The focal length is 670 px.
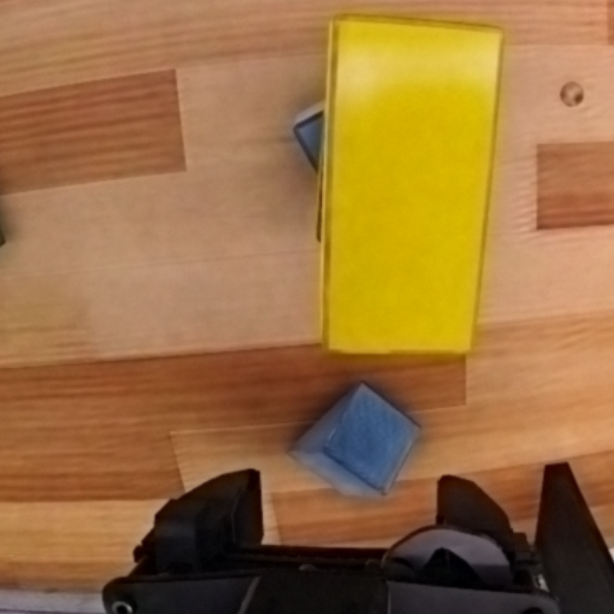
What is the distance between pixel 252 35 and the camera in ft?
0.60

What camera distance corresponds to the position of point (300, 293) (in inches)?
8.39

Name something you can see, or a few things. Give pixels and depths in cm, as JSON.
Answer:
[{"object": "blue block", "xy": [360, 432], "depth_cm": 21.8}, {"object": "yellow block", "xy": [392, 192], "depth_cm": 11.1}]

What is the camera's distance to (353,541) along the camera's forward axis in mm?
252

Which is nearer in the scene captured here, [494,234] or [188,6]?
[188,6]

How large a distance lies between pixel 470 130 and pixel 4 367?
7.33 inches

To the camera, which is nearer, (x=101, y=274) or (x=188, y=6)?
(x=188, y=6)

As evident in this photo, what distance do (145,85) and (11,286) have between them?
0.267 feet

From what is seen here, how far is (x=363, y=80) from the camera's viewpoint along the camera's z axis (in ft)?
0.34

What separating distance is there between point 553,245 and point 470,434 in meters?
0.07

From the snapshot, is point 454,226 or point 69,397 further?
point 69,397

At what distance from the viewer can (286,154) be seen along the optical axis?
0.20 metres

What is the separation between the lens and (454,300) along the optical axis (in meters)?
0.12

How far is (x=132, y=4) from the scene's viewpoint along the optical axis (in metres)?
0.18

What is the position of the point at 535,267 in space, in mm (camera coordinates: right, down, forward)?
(74, -13, 209)

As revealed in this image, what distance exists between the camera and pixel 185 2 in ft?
0.59

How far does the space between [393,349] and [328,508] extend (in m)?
0.14

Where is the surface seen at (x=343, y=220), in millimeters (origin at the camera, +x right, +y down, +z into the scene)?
(6, -15, 113)
